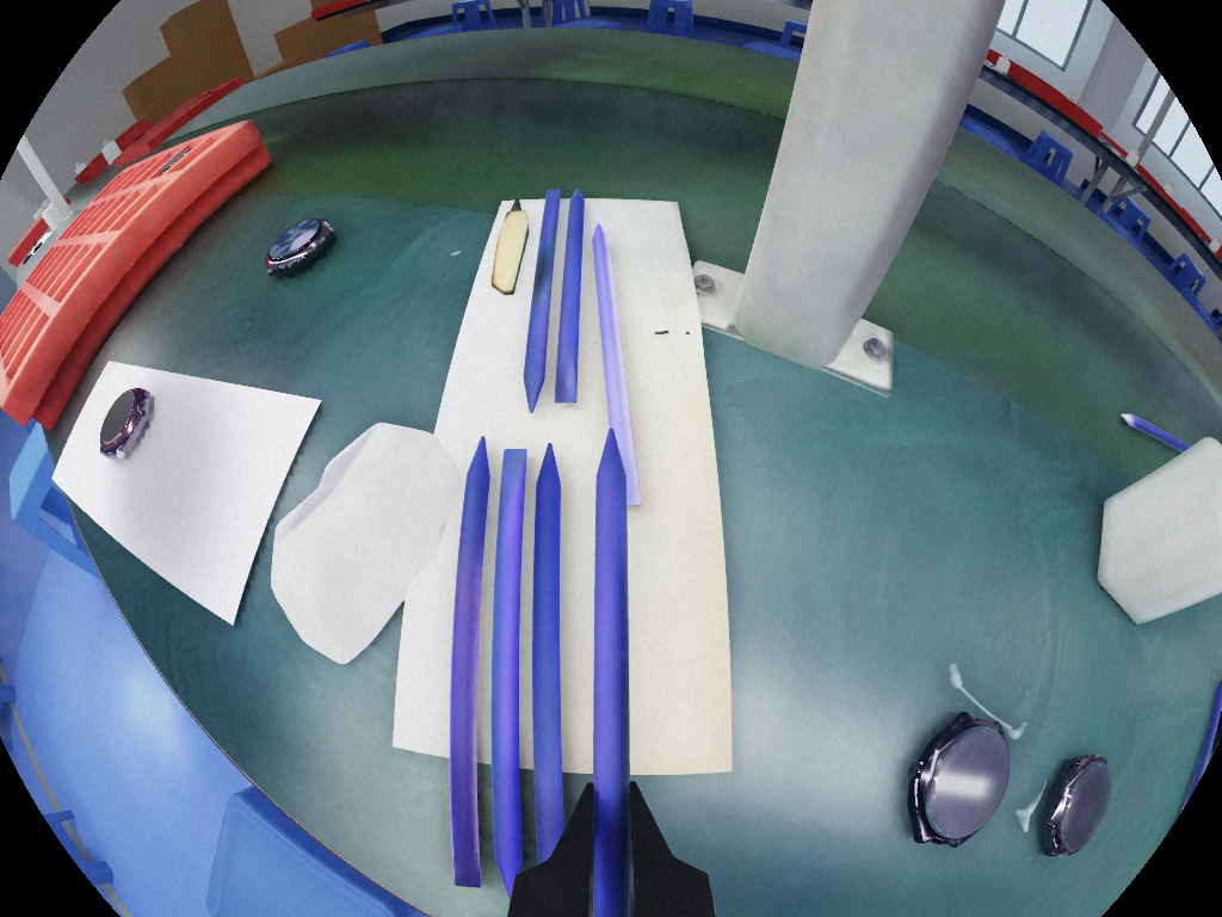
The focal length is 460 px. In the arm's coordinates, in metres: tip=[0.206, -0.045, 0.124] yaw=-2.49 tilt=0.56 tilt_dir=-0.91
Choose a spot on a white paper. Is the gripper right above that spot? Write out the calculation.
White paper: pixel (183, 512)
Where the gripper would land: (611, 760)
Gap right in the picture ~ -0.201 m
Gap up in the picture ~ 0.071 m
Picture right, in the arm's axes = (cos(yaw), sin(yaw)) = (cos(-2.49), sin(-2.49)) = (-0.795, -0.606)
Picture up, in the arm's axes = (-sin(yaw), cos(yaw)) = (0.606, -0.795)
Move = gap right * picture right + gap up * picture up = -0.201 * (-0.795, -0.606) + 0.071 * (0.606, -0.795) = (0.203, 0.065) m
New position = tip + move = (0.206, -0.045) + (0.203, 0.065) = (0.409, 0.020) m
Distance to move = sqrt(0.203**2 + 0.065**2) = 0.213 m
Lined up (within 0.02 m)? 0.213 >= 0.02, so no
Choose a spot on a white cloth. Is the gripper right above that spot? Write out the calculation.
White cloth: pixel (406, 484)
Where the gripper would land: (611, 760)
Gap right in the picture ~ -0.071 m
Gap up in the picture ~ 0.085 m
Picture right, in the arm's axes = (cos(yaw), sin(yaw)) = (cos(-2.49), sin(-2.49)) = (-0.795, -0.606)
Picture up, in the arm's axes = (-sin(yaw), cos(yaw)) = (0.606, -0.795)
Move = gap right * picture right + gap up * picture up = -0.071 * (-0.795, -0.606) + 0.085 * (0.606, -0.795) = (0.108, -0.025) m
New position = tip + move = (0.206, -0.045) + (0.108, -0.025) = (0.314, -0.070) m
Distance to move = sqrt(0.108**2 + (-0.025)**2) = 0.111 m
Lined up (within 0.02 m)? 0.111 >= 0.02, so no
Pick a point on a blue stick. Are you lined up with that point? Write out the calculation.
Blue stick: pixel (468, 555)
Where the gripper would land: (611, 760)
Gap right in the picture ~ -0.045 m
Gap up in the picture ~ 0.062 m
Picture right, in the arm's axes = (cos(yaw), sin(yaw)) = (cos(-2.49), sin(-2.49)) = (-0.795, -0.606)
Picture up, in the arm's axes = (-sin(yaw), cos(yaw)) = (0.606, -0.795)
Move = gap right * picture right + gap up * picture up = -0.045 * (-0.795, -0.606) + 0.062 * (0.606, -0.795) = (0.073, -0.022) m
New position = tip + move = (0.206, -0.045) + (0.073, -0.022) = (0.279, -0.067) m
Distance to move = sqrt(0.073**2 + (-0.022)**2) = 0.076 m
Lined up (within 0.02 m)? 0.076 >= 0.02, so no
